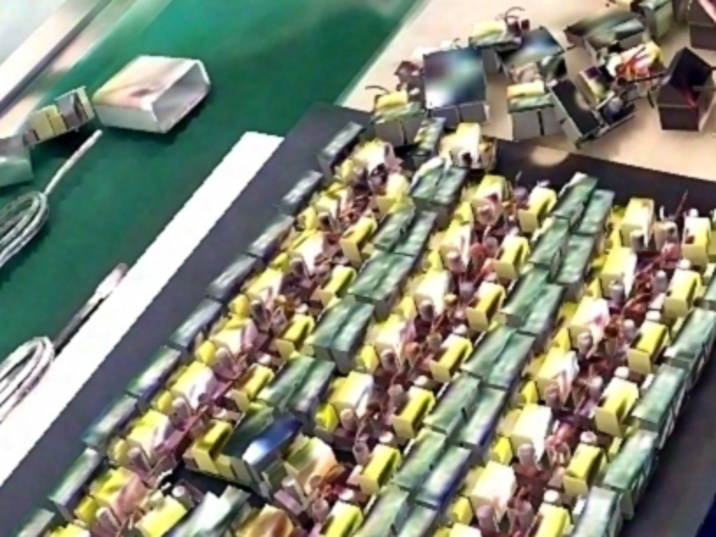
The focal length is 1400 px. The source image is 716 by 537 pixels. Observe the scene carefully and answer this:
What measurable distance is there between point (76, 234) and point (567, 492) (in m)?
0.506

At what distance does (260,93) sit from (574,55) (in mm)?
272

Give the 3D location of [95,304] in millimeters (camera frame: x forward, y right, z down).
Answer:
(1066, -201, 28)

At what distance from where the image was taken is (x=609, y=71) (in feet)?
3.518

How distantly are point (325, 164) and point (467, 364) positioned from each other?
0.829 ft

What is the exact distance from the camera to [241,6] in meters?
1.319

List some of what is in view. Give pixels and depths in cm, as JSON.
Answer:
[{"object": "small circuit module", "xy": [690, 95], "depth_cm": 99.9}]

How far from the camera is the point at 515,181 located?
1025 mm

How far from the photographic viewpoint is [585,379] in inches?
33.73

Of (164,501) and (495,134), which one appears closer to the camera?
(164,501)

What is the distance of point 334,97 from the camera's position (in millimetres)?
1178

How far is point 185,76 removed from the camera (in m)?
1.227

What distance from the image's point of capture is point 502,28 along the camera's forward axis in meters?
1.122

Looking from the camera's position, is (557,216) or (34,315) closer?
(557,216)

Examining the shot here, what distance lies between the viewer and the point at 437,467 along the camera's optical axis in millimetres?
815

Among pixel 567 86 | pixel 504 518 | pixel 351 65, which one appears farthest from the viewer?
pixel 351 65

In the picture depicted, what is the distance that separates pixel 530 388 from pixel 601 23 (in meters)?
0.369

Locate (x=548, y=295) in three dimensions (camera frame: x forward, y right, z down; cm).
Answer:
(89.1, 12.1, 1.7)
